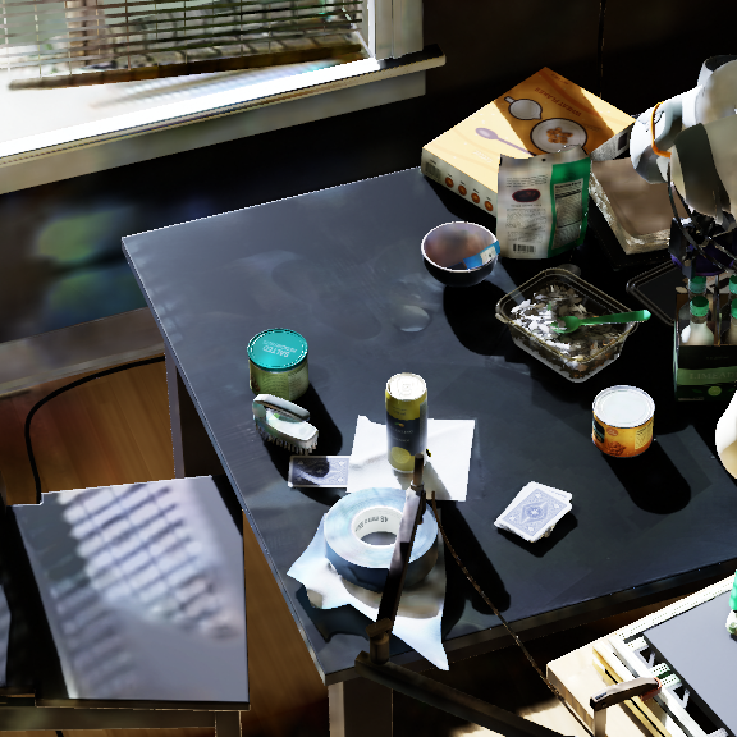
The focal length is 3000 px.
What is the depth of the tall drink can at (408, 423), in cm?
409.8
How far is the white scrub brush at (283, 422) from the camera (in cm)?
445.7
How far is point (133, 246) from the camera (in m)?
4.55
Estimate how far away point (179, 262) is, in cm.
452.4
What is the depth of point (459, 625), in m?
3.99
